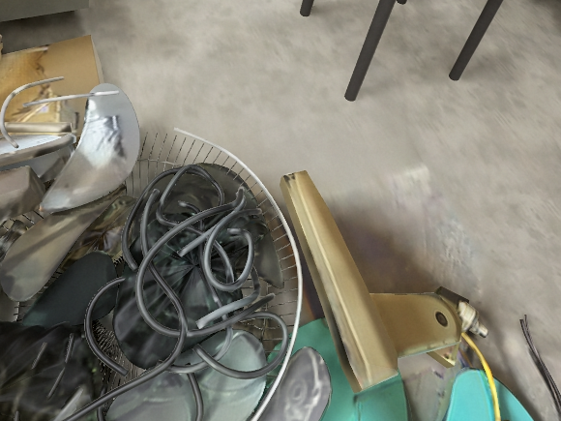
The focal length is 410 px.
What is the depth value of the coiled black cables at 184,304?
~0.374 meters.
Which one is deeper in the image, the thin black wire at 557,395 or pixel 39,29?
Pixel 39,29.
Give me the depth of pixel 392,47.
~0.705 meters.
